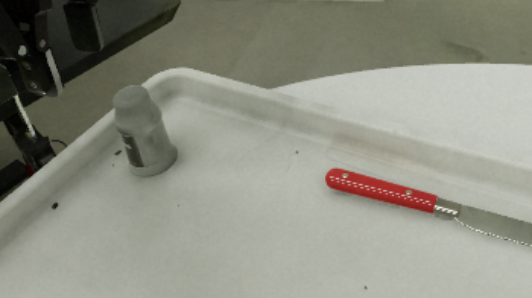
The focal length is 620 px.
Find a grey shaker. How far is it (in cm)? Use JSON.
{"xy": [145, 131], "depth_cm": 49.2}
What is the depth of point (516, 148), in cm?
49.2
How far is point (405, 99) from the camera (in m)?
0.562
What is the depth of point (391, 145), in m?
0.488
